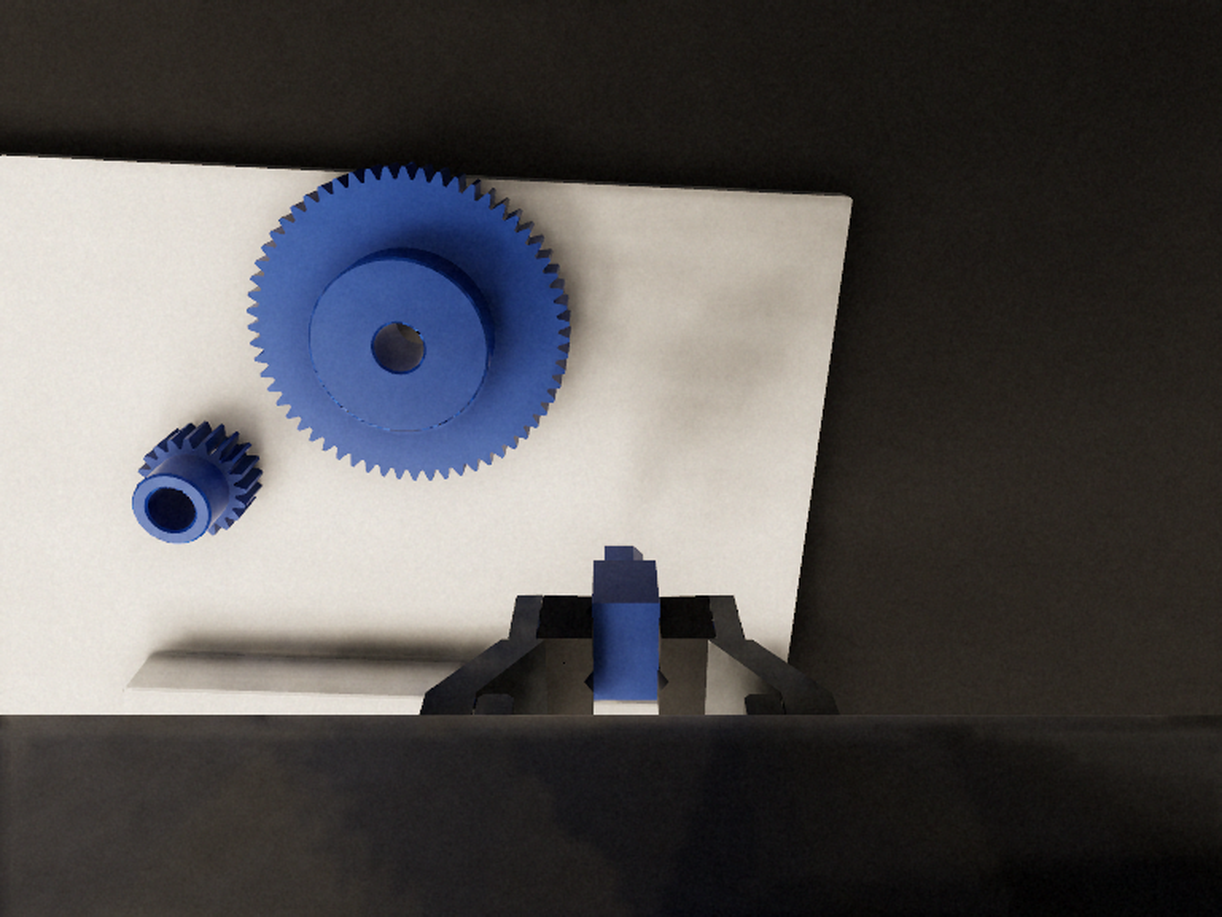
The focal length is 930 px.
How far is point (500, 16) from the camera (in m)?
0.18
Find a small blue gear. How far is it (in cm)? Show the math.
Pixel: (212, 479)
Edges: (146, 533), (236, 442)
Size in pixels = √((236 − 146)² + (533 − 442)²) = 128 px
Real size ≈ 2.6 cm
Depth = focal length × real size ÷ size in pixels = 930 × 2.6 ÷ 128 = 18.9 cm
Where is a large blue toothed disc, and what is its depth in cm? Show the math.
Pixel: (341, 263)
Edges: (251, 321), (569, 321)
Size in pixels = 569 − 251 = 318 px
Real size ≈ 6.2 cm
Depth = focal length × real size ÷ size in pixels = 930 × 6.2 ÷ 318 = 18.1 cm
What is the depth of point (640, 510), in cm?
20.8
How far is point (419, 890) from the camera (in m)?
0.10
